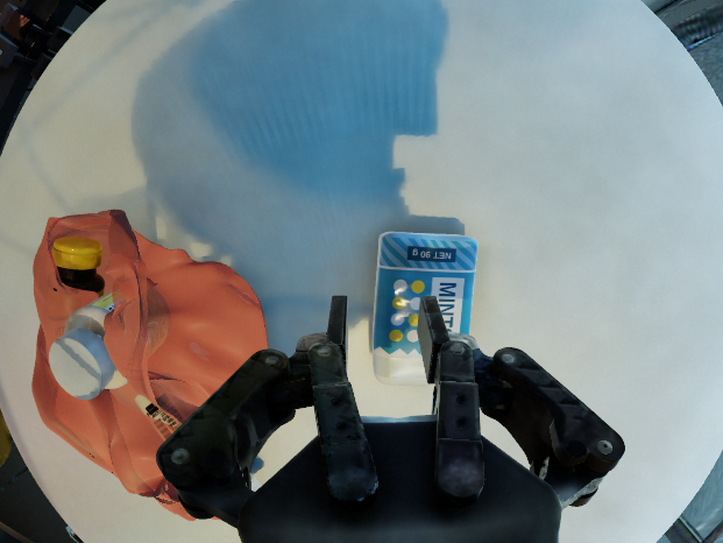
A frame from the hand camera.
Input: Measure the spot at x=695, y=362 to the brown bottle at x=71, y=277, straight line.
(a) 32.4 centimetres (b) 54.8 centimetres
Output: b
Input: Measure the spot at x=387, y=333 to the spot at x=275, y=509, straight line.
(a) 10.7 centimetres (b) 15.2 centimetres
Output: b
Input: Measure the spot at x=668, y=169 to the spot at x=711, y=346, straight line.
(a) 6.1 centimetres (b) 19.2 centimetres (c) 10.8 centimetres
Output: b
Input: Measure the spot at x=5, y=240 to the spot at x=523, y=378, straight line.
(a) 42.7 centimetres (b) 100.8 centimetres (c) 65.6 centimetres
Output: a
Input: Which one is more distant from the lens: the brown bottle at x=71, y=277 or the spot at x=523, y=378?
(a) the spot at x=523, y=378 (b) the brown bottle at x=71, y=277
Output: b
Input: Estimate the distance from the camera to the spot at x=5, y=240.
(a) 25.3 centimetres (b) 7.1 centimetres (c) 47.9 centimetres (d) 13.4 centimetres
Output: a
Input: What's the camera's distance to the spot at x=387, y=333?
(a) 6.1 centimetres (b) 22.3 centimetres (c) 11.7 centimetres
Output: b
